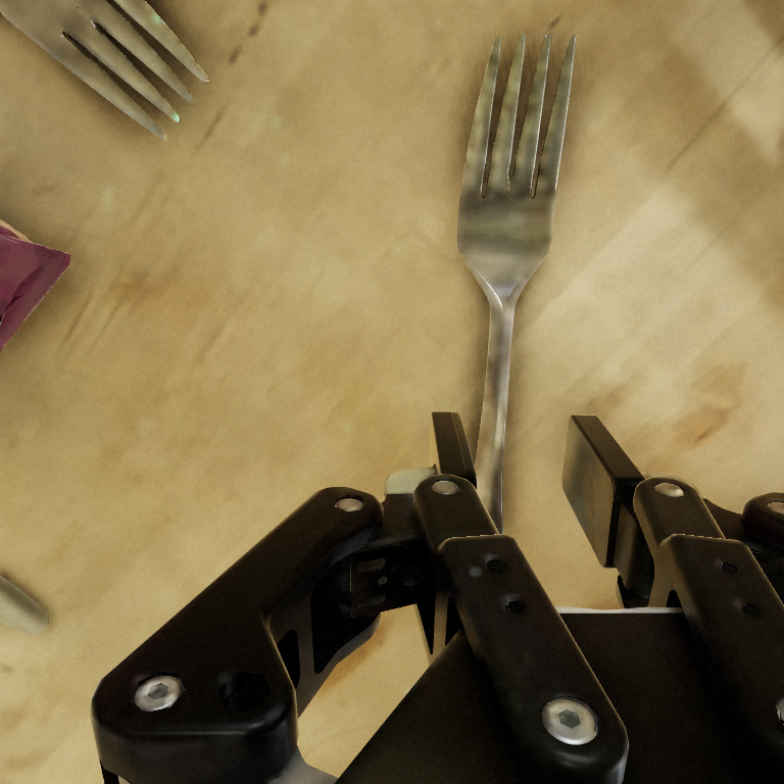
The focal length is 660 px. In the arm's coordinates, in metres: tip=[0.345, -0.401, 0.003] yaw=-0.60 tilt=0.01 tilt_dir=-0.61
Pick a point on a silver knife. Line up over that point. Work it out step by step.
Silver knife: at (12, 609)
Going straight down, the gripper lands at: (495, 409)
Error right in the picture ≈ -0.160 m
Error up in the picture ≈ -0.080 m
Picture right, in the arm's axes = (cos(yaw), sin(yaw)) = (cos(-0.60), sin(-0.60)) = (0.825, -0.565)
Picture up, in the arm's axes = (-sin(yaw), cos(yaw)) = (0.565, 0.825)
Move = error right * picture right + error up * picture up = -0.160 * (0.825, -0.565) + (-0.080) * (0.565, 0.825) = (-0.177, 0.024) m
Goal = tip + move = (0.345, -0.401) + (-0.177, 0.024) = (0.168, -0.377) m
Distance to move = sqrt((-0.177)^2 + 0.024^2) = 0.179 m
Lined up before moving (within 0.02 m)? 0.179 >= 0.02, so no
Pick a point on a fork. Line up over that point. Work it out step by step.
Fork: at (495, 246)
Going straight down, the gripper lands at: (495, 409)
Error right in the picture ≈ -0.002 m
Error up in the picture ≈ 0.046 m
Picture right, in the arm's axes = (cos(yaw), sin(yaw)) = (cos(-0.60), sin(-0.60)) = (0.825, -0.565)
Picture up, in the arm's axes = (-sin(yaw), cos(yaw)) = (0.565, 0.825)
Move = error right * picture right + error up * picture up = -0.002 * (0.825, -0.565) + 0.046 * (0.565, 0.825) = (0.024, 0.039) m
Goal = tip + move = (0.345, -0.401) + (0.024, 0.039) = (0.369, -0.362) m
Distance to move = sqrt(0.024^2 + 0.039^2) = 0.046 m
Lined up before moving (within 0.02 m)? 0.046 >= 0.02, so no
